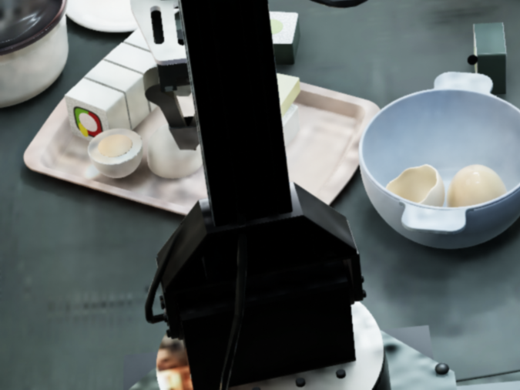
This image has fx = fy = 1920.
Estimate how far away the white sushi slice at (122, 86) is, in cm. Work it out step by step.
Actual span ≈ 5.0 cm
Opposite edges: (100, 62), (147, 114)
Span in the image = √((147 − 100)² + (114 − 62)²) = 70 px
Depth = focal length × actual span / span in the image = 1920 × 5.0 / 70 = 137.1 cm
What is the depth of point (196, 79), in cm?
90.0
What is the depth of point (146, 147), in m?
1.341
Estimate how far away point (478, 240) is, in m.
1.233
